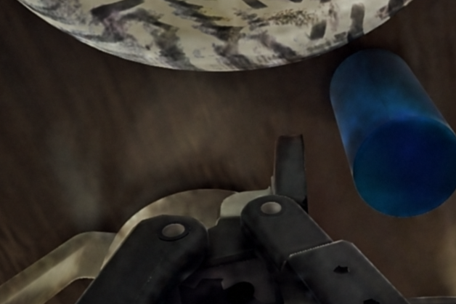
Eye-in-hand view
Is pixel <264, 9> rightward of where the gripper currently is?

no

Determine the axial distance between the fingertips and pixel <264, 9>. Use metres.

0.017 m

